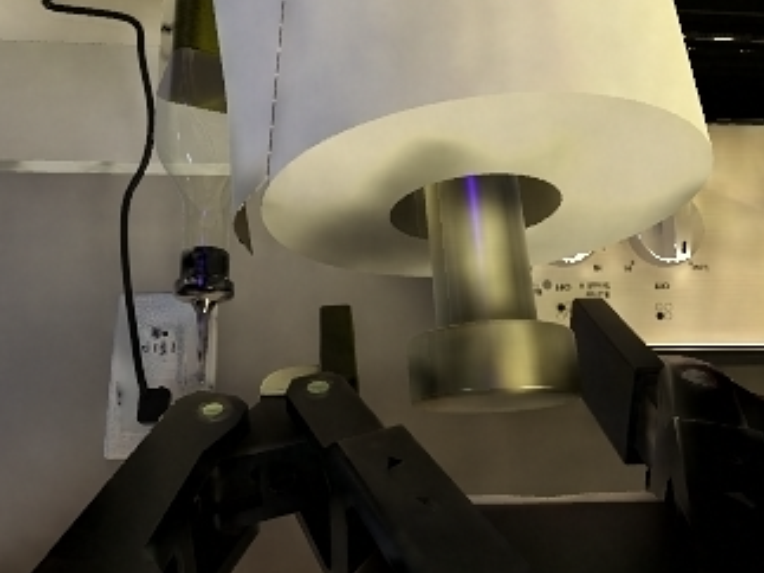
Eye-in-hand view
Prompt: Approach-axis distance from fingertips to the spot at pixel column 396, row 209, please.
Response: I'd say 1.0 cm.

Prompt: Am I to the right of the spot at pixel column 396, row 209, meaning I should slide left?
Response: yep

